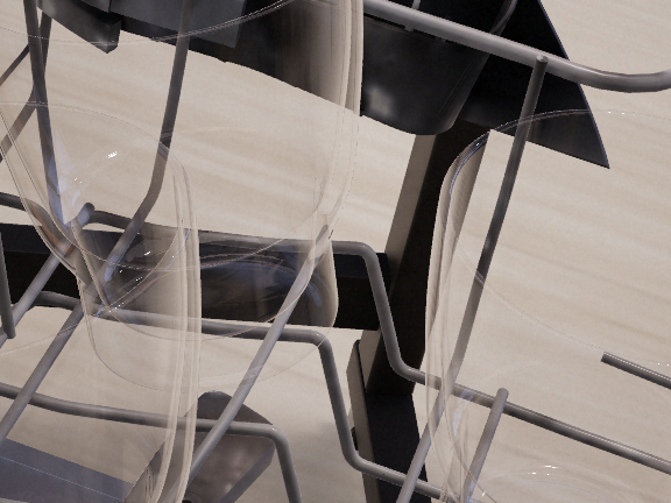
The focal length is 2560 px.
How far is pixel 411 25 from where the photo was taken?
2.081ft

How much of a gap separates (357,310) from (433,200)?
0.094 meters

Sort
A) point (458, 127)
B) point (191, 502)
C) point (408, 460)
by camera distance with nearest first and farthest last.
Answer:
point (191, 502)
point (458, 127)
point (408, 460)

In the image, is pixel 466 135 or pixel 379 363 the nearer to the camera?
pixel 466 135

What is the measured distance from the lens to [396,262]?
139.0cm

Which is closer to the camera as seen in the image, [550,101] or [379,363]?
[550,101]

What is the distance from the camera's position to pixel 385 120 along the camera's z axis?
663mm

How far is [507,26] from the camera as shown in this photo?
66.4 centimetres

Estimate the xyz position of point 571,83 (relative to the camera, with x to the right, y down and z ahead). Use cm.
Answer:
(6.1, -4.4, 66.6)

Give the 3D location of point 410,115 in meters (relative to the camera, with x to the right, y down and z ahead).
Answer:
(0.019, -0.035, 0.659)

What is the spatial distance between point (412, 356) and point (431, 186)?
0.124m

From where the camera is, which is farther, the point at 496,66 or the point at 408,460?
the point at 408,460

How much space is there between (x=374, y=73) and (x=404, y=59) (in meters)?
0.011

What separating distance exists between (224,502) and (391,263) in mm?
707

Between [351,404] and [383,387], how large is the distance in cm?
3.9

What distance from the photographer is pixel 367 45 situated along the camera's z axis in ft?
2.133

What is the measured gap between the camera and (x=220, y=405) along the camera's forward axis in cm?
72.5

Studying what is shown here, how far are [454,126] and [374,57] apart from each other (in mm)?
667

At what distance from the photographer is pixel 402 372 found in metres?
0.689

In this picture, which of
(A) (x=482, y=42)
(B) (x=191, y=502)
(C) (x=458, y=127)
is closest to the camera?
(A) (x=482, y=42)

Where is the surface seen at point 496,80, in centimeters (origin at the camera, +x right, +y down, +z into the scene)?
(4.2, -4.5, 66.9)

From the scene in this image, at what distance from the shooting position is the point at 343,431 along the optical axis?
65.1 cm

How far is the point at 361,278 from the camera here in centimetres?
139.6
